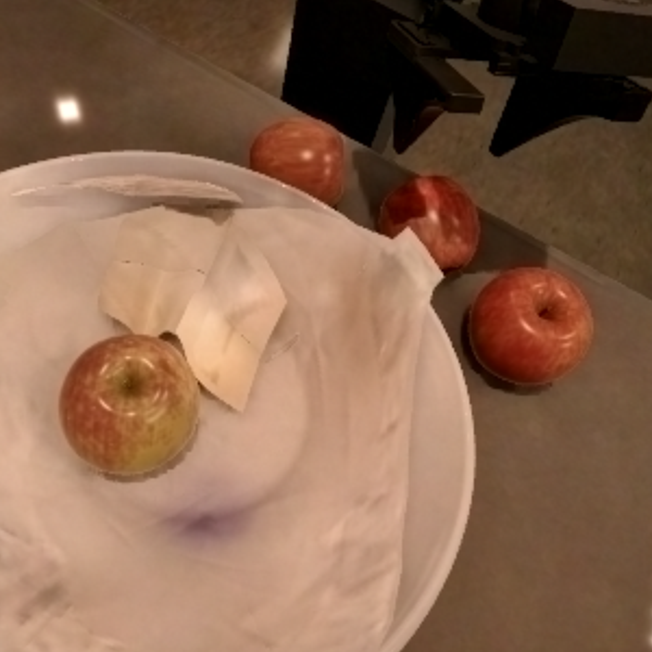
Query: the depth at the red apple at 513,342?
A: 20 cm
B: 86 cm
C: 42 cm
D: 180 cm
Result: C
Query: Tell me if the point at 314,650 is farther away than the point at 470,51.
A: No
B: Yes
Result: A
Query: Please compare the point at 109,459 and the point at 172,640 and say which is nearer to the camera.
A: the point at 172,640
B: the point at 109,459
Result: A
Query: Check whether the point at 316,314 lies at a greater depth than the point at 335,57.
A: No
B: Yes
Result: A
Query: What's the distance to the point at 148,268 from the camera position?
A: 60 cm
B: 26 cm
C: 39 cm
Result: C
